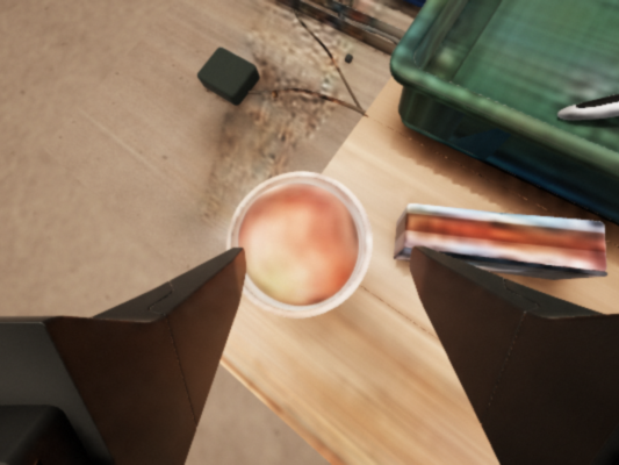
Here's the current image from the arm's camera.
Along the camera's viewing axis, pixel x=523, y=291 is 0.07 metres out.
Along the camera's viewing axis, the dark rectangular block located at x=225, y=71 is 0.84 metres out.
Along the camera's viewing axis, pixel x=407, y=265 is 0.26 metres out.
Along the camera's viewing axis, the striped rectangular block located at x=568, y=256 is 0.20 metres out.
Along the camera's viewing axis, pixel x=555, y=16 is 0.28 metres out.
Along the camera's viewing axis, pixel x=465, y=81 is 0.27 metres out.
